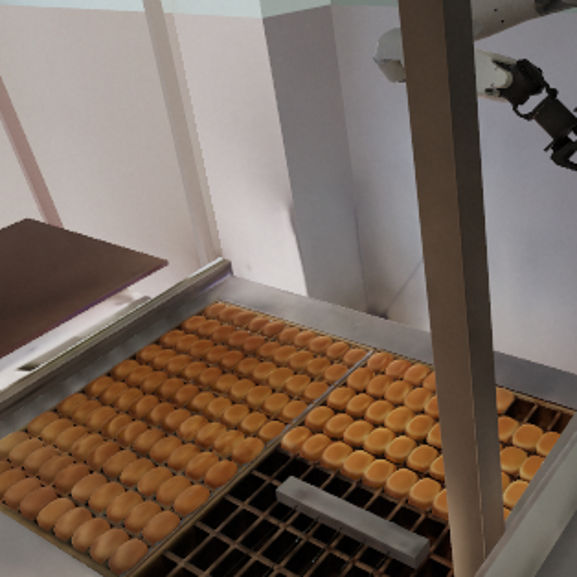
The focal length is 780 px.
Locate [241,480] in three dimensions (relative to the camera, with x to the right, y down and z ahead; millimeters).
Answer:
(-70, 330, 1497)

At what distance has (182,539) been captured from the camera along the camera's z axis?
1421 millimetres

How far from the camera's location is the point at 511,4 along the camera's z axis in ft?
4.969

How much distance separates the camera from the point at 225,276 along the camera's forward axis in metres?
2.165

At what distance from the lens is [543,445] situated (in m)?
1.387

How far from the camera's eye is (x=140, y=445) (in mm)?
1622

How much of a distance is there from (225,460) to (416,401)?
0.369m

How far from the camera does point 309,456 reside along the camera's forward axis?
1501 millimetres

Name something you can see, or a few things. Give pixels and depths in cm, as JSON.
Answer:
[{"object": "gridded baking mould", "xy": [57, 541], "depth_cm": 146.6}]

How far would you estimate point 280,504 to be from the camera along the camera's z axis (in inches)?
56.39

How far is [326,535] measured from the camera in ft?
4.530

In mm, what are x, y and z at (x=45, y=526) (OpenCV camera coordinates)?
(-391, 385, 1504)
